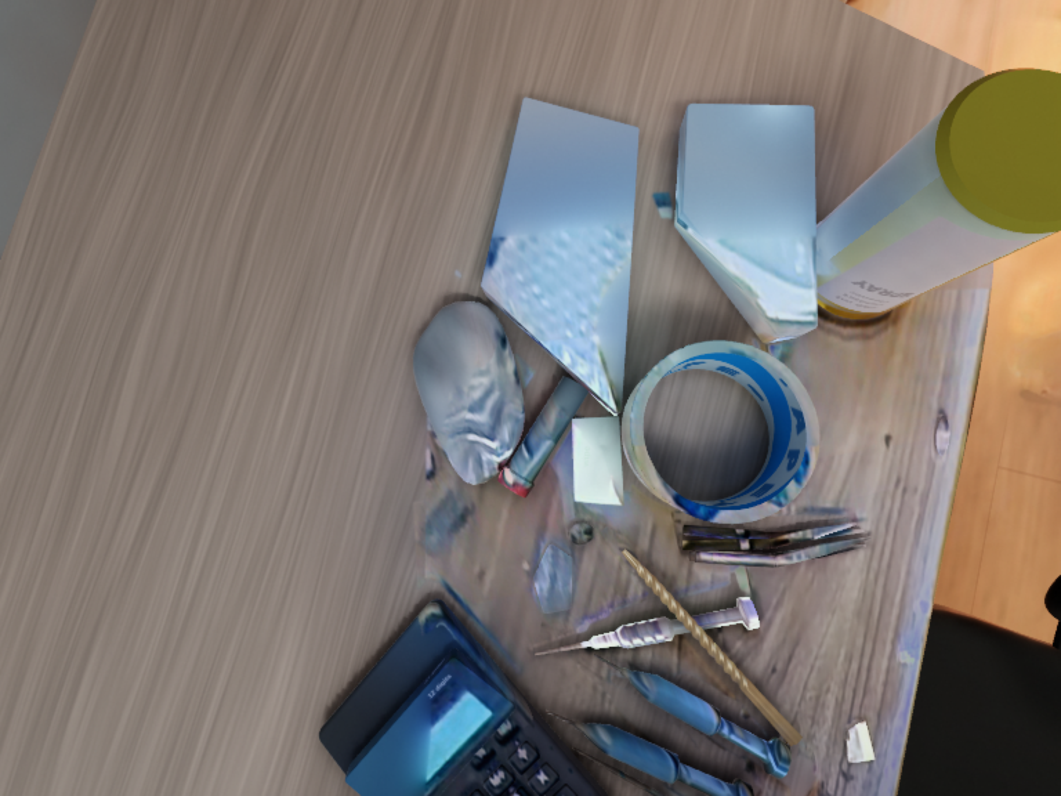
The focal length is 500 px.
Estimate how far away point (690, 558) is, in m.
0.288
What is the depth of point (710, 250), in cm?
28.8
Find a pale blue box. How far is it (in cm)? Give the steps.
Location: (735, 199)
Opposite edges: (743, 105), (746, 321)
Span in pixels = sqrt((746 - 743)^2 + (321 - 105)^2) = 216 px
Physical span ≈ 12.7 cm
Distance = focal length * physical span / span in pixels = 500 * 12.7 / 216 = 29.4 cm
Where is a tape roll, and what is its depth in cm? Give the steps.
Location: (757, 503)
Opposite edges: (654, 365), (790, 501)
Span in pixels = sqrt((790 - 654)^2 + (501 - 365)^2) = 192 px
Physical span ≈ 9.2 cm
Distance = focal length * physical span / span in pixels = 500 * 9.2 / 192 = 24.0 cm
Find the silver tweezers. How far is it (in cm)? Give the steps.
Location: (777, 561)
Opposite edges: (695, 562), (856, 549)
Span in pixels = sqrt((856 - 695)^2 + (562 - 549)^2) = 162 px
Physical span ≈ 9.2 cm
Distance = focal length * physical span / span in pixels = 500 * 9.2 / 162 = 28.4 cm
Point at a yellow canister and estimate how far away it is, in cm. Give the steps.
Location: (886, 249)
Opposite edges: (914, 135), (976, 269)
Span in pixels = sqrt((976 - 914)^2 + (269 - 135)^2) = 148 px
Physical span ≈ 6.3 cm
Distance = focal length * physical span / span in pixels = 500 * 6.3 / 148 = 21.3 cm
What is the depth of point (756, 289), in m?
0.281
